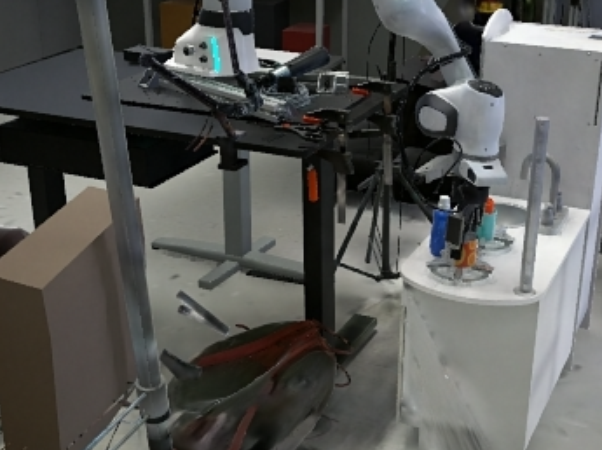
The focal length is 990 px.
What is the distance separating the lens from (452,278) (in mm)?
1963

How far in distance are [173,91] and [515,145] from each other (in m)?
0.83

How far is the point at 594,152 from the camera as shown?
90.93 inches

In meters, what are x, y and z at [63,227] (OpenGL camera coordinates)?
(-0.242, -0.003, -1.018)

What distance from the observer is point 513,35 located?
94.18 inches

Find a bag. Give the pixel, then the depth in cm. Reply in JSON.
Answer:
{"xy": [250, 393], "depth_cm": 212.8}

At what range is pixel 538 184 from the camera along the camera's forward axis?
72.73 inches

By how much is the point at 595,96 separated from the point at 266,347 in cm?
95.3

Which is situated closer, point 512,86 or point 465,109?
point 465,109

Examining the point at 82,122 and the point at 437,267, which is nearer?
the point at 437,267

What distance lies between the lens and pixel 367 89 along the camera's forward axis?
2319 millimetres

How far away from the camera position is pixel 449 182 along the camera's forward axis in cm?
348.2

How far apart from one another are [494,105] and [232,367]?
2.865ft

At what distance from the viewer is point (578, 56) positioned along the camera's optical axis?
88.56 inches

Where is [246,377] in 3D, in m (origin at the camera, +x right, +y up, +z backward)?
(-0.124, -0.351, -2.275)

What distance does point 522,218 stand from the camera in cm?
236.3

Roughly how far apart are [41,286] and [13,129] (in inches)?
63.06
